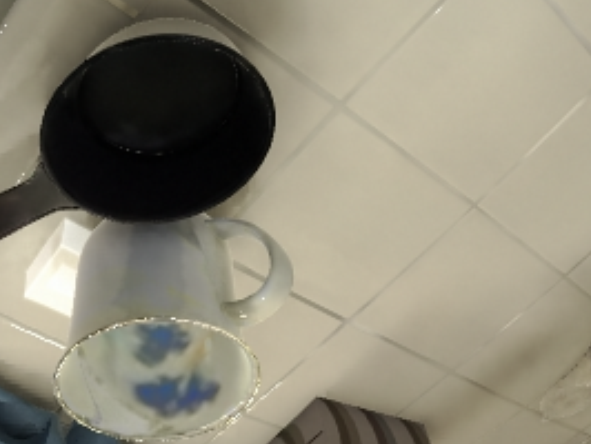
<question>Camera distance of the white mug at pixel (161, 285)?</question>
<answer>27.1 cm</answer>
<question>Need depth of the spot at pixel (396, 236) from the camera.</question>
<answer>38.5 cm</answer>
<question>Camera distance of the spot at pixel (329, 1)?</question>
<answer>29.0 cm</answer>
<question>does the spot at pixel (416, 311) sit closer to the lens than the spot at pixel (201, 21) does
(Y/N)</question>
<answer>N</answer>
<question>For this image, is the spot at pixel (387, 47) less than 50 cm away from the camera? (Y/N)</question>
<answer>Y</answer>
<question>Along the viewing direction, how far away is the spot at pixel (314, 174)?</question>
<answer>34.8 cm</answer>
